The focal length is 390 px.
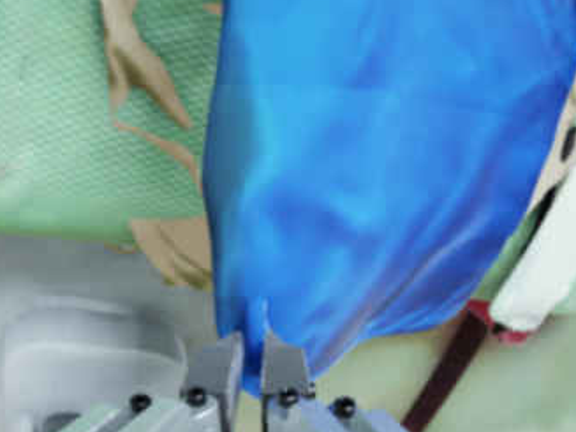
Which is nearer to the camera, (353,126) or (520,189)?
(353,126)

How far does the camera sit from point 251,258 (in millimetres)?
132

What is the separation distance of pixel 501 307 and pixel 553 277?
0.16 meters

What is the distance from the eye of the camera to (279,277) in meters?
0.14

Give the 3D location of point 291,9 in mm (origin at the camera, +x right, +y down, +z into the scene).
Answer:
(2, -74, 127)

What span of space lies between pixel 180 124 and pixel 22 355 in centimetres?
31.4

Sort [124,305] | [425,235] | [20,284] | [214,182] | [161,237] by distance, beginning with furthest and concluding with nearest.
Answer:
[124,305] > [20,284] > [161,237] > [425,235] > [214,182]

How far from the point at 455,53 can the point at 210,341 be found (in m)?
0.48

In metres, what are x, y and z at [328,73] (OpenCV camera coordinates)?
(0.015, -0.052, 0.136)

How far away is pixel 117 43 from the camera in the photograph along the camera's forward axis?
0.19 meters

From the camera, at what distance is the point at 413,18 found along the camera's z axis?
0.14m

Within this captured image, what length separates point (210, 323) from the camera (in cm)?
51.8

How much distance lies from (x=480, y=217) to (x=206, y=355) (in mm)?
178

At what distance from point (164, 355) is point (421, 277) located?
32.4 cm

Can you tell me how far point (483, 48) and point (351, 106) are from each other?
9.0 centimetres

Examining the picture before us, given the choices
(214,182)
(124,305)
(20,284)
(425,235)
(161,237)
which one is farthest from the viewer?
(124,305)

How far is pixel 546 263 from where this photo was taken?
0.46 meters

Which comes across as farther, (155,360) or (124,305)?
(124,305)

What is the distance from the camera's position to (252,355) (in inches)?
5.24

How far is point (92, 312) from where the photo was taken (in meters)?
0.42

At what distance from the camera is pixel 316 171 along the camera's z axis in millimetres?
137

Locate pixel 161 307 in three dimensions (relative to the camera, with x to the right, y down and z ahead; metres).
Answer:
(-0.162, 0.115, 0.472)

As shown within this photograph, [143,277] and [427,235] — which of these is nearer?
[427,235]
